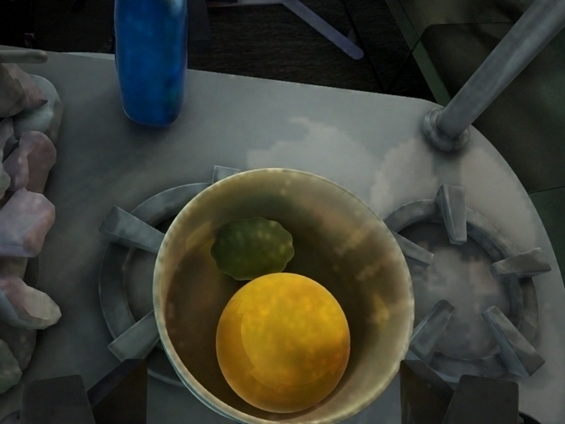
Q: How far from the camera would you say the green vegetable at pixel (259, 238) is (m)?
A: 0.228 m
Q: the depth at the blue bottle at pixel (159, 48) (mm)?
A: 260 mm
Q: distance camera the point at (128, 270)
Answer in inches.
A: 10.8 in
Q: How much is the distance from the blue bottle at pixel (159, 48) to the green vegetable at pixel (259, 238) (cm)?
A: 13.0 cm
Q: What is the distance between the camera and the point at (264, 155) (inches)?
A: 13.3 in
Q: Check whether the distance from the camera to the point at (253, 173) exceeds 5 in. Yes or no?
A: yes
